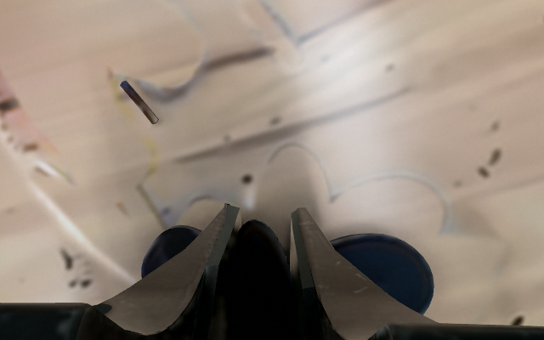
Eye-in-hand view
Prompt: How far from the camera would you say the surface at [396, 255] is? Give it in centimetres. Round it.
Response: Approximately 14 centimetres.

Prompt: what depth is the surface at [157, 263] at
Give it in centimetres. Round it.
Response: About 15 centimetres.

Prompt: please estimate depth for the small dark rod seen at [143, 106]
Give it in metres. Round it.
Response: Its depth is about 0.15 metres.

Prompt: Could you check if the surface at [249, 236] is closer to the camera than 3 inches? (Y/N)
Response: N

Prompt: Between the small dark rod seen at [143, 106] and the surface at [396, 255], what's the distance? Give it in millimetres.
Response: Just about 90 millimetres.

